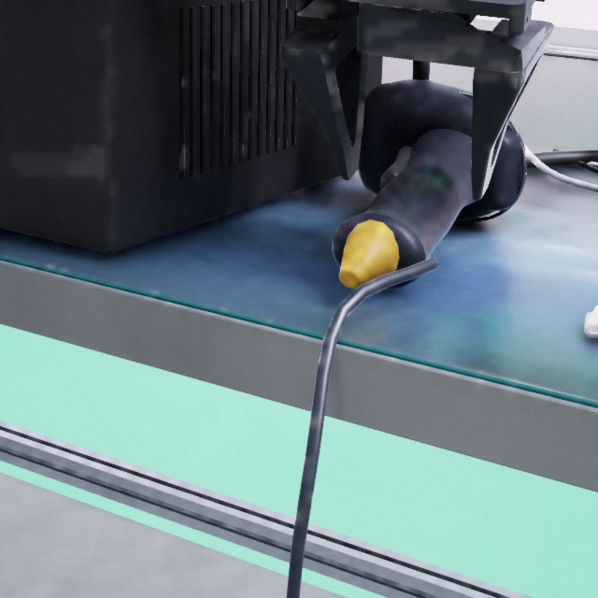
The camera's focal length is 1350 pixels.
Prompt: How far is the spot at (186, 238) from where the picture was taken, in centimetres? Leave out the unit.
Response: 65.5

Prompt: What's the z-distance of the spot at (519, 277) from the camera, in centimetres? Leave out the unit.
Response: 60.8

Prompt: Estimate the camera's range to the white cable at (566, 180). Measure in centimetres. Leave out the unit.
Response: 77.8

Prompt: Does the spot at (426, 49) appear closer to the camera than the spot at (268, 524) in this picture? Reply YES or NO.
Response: YES.

